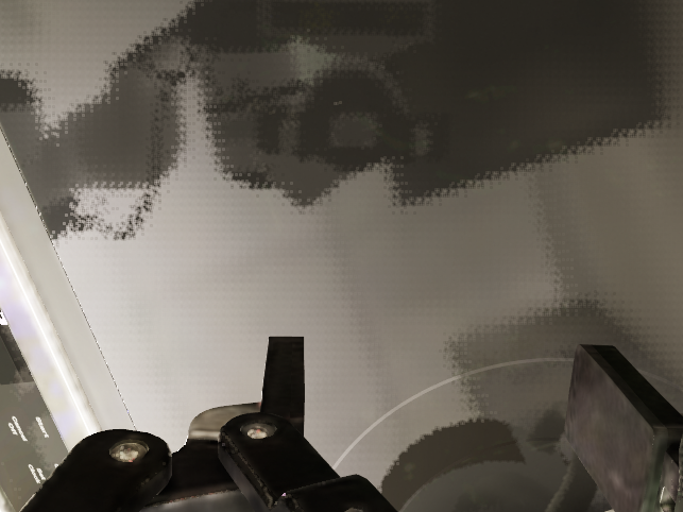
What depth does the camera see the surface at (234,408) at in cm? Approx. 13.7 centimeters.
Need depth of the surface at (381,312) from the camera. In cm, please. Approx. 34.4 centimeters.
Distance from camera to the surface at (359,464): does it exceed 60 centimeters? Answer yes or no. No.
